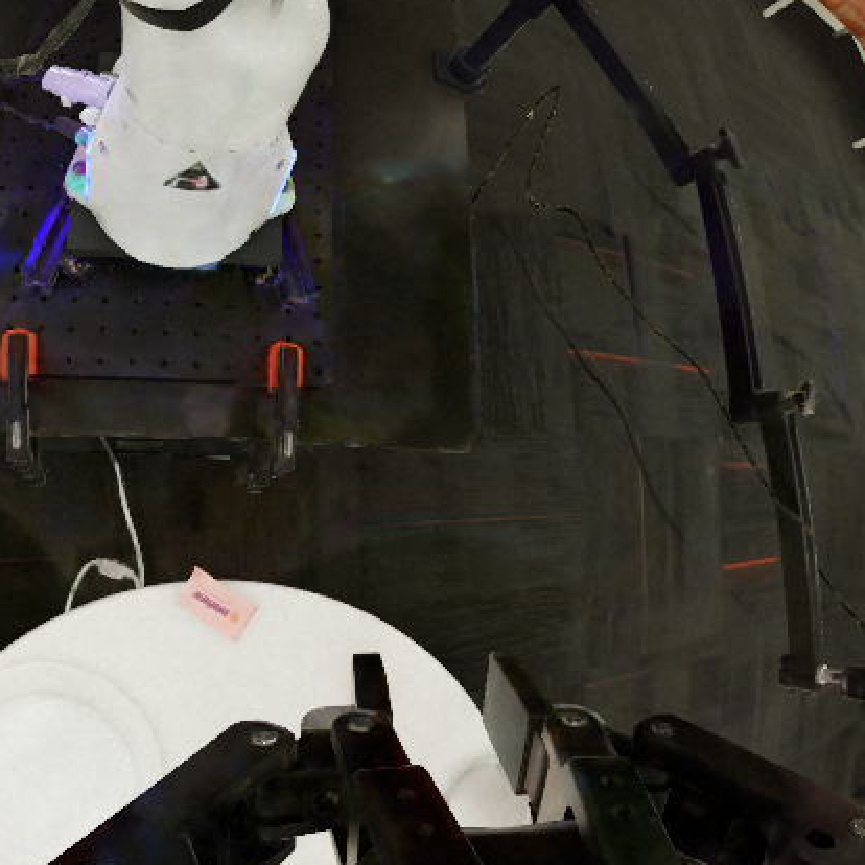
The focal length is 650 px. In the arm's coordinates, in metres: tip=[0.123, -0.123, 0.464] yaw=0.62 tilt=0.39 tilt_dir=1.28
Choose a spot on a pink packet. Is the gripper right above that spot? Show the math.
Pink packet: at (205, 588)
Spot straight below the gripper: (219, 588)
Error right in the image ≈ -0.011 m
Error up in the image ≈ 0.000 m
Image right, in the arm's axes = (cos(yaw), sin(yaw)) = (cos(0.62), sin(0.62)) = (0.814, 0.581)
Image up, in the arm's axes = (-sin(yaw), cos(yaw)) = (-0.581, 0.814)
Move = error right × image right + error up × image up = -0.011 × (0.814, 0.581) + 0.000 × (-0.581, 0.814) = (-0.009, -0.006) m
Goal = tip + move = (0.123, -0.123) + (-0.009, -0.006) = (0.114, -0.129) m
Length of the move = √((-0.009)² + (-0.006)²) = 0.011 m
Lined up (within 0.02 m)? 0.011 < 0.02, so yes
